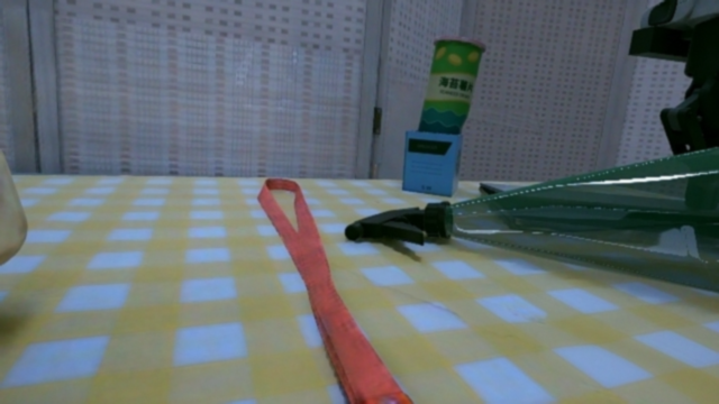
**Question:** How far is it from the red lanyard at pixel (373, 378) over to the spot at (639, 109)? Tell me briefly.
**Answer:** I'd say 53.0in.

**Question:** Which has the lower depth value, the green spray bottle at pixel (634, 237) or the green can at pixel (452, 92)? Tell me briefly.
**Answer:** The green spray bottle is closer to the camera.

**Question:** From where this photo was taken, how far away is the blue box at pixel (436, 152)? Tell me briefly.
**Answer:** The depth is 22.0in.

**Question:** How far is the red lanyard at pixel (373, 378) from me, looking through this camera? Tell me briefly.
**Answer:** About 5.9in from the camera.

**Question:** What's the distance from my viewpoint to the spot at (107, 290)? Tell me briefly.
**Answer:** Approximately 8.5in.

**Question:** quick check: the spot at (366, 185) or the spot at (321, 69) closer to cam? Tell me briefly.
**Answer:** It looks like the spot at (366, 185) is nearer.

